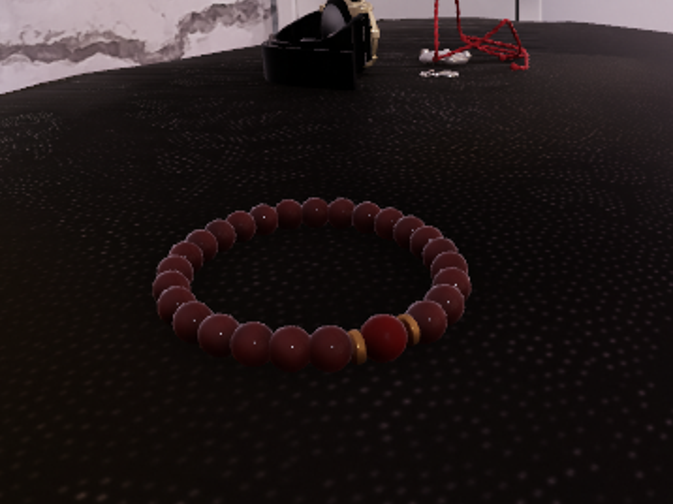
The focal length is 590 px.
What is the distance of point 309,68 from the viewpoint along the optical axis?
0.285 meters

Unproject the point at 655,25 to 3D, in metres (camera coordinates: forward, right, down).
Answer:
(1.271, 0.835, -0.534)

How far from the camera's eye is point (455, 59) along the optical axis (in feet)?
1.110

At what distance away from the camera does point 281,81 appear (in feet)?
0.983

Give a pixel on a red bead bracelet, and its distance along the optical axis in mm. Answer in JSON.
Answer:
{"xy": [333, 346], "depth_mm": 90}

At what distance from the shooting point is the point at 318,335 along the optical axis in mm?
91

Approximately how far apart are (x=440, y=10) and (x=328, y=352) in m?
1.709

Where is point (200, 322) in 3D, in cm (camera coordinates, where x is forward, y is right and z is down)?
(9.7, -2.3, 1.2)

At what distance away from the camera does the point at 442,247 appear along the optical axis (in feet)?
0.386

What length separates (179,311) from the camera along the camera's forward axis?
0.319 ft

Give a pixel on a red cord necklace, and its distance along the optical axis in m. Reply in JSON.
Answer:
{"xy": [450, 55], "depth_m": 0.334}

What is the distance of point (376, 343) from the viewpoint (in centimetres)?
9.1

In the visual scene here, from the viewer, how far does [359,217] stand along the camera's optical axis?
13.6 cm
